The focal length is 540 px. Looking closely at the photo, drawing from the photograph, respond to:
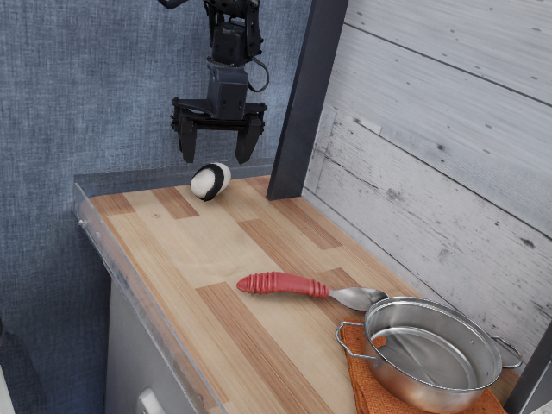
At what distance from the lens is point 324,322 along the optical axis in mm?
459

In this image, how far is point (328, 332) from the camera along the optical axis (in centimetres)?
44.8

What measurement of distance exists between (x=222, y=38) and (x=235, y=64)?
2.7cm

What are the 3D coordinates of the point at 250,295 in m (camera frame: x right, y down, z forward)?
(-0.022, 0.077, 0.471)

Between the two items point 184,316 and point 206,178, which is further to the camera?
point 206,178

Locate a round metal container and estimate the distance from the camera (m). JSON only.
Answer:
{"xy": [439, 354], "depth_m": 0.437}

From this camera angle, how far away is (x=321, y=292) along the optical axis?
1.553 ft

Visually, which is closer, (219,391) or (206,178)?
(219,391)

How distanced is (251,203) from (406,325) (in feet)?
0.77

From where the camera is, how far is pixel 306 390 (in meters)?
0.39

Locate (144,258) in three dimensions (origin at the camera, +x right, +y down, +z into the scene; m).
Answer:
(-0.119, 0.047, 0.489)

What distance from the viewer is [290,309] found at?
46.5cm

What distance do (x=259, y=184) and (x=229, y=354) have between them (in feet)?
0.97

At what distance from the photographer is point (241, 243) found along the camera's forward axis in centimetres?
54.0

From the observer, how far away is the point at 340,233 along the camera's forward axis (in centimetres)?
59.6

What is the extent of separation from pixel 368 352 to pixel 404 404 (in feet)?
0.14

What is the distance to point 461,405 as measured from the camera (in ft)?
1.24

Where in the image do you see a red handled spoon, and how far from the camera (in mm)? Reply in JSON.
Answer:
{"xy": [360, 299], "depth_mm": 493}

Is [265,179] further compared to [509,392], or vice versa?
[265,179]
